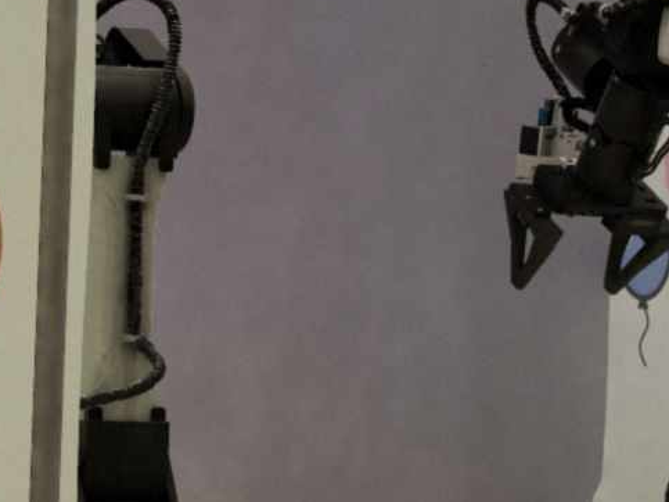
Seen from the camera, point 186,81 lies at a depth of 4.10 m.
Point 558,0 has a depth from the camera of 4.67 m.
Point 585,71 is at a depth of 4.63 m.
Point 103,186 sits 4.07 m from the camera.
The Euclidean distance from point 585,71 to point 129,366 measures 0.70 m.
Point 554,233 sits 4.60 m from the camera.
